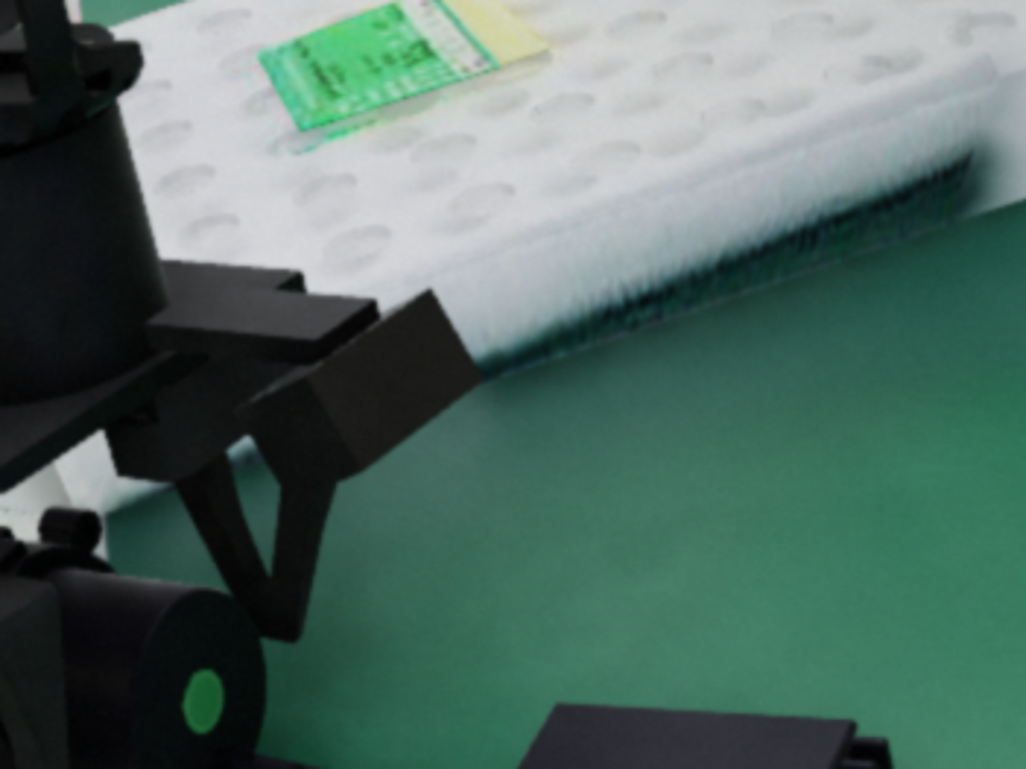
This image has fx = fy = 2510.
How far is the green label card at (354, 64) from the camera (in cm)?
86.6
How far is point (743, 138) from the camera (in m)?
0.75
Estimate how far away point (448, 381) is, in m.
0.51
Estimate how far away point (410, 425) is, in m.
0.50
